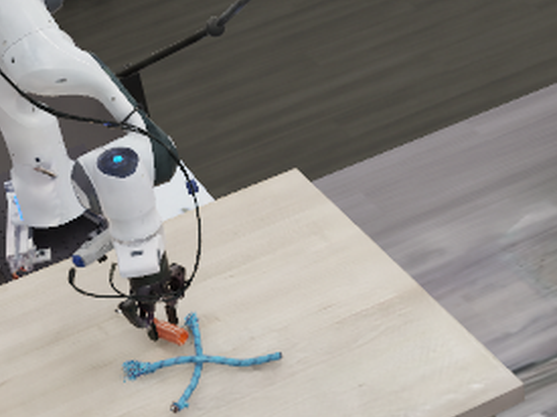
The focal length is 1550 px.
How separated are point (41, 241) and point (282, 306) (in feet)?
2.41

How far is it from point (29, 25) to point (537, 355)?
174.1 cm

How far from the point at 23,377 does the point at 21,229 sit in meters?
0.60

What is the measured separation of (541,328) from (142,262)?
1.66 meters

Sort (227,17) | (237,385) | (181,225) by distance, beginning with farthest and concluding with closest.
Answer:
1. (227,17)
2. (181,225)
3. (237,385)

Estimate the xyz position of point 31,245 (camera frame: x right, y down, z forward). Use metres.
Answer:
(-0.502, 0.076, 3.155)

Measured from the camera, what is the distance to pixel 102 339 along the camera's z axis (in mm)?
2712

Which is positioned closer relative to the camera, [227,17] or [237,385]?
[237,385]

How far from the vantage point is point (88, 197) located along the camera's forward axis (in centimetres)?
252.7

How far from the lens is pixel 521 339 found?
3873mm

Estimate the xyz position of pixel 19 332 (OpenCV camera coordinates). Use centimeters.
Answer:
(-46.3, 22.3, 276.7)

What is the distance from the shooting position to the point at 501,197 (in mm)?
4414

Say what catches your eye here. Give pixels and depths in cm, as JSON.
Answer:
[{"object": "blue rope", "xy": [140, 367], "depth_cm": 260.7}]

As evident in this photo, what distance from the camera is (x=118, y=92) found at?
2614 millimetres

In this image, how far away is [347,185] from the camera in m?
4.60

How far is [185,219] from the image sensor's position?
117.72 inches

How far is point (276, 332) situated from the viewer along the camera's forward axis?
2646 millimetres
